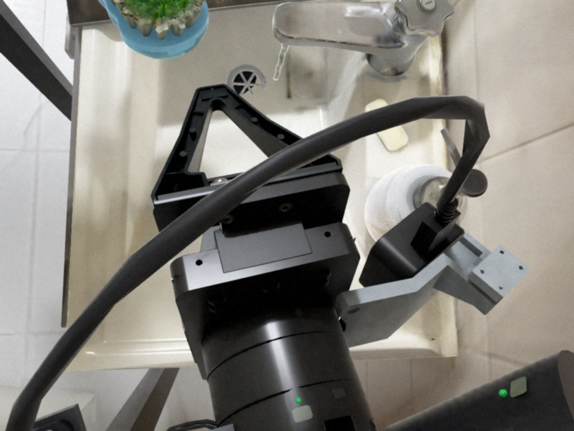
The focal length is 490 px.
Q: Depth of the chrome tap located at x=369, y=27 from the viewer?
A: 42.1 cm
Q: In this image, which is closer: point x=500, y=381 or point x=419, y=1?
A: point x=500, y=381
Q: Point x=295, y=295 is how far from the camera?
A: 18.3 cm
